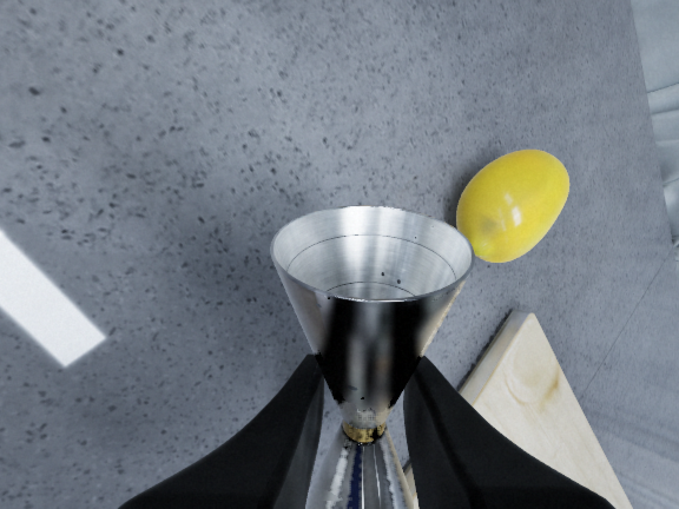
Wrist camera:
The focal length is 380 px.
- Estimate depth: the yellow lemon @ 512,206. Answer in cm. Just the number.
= 20.2
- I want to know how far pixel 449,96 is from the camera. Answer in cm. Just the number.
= 24.4
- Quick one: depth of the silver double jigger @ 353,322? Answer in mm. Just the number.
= 73
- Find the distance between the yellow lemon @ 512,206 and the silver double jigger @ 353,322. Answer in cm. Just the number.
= 16.5
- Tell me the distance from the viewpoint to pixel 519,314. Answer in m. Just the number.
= 0.282
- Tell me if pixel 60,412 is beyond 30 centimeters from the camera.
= No
